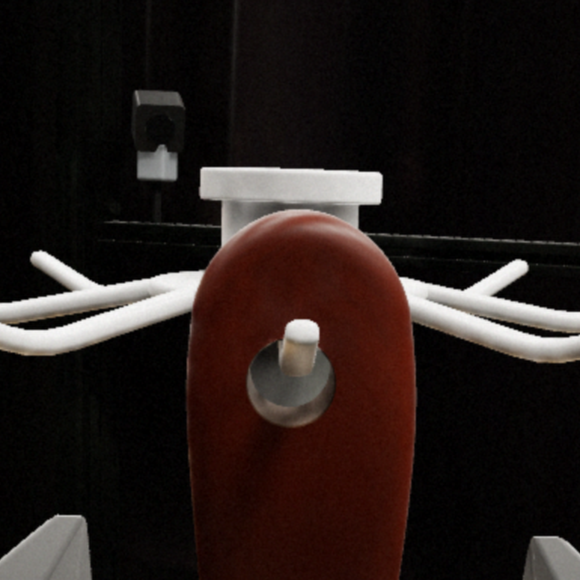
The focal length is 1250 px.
* **front-most of the white hook stand at (155,305), the spot at pixel (68,562):** The spot at pixel (68,562)
* **depth of the spot at pixel (363,199):** 167 mm
* **the spot at pixel (448,311) farther than the spot at pixel (354,546) by:** 25 mm
* **the spot at pixel (561,341) observed depth:** 146 mm
* **dist the white hook stand at (155,305) to the spot at pixel (354,546):** 43 mm
* **depth of the spot at pixel (353,195):** 166 mm
* **range to the spot at pixel (350,345):** 130 mm
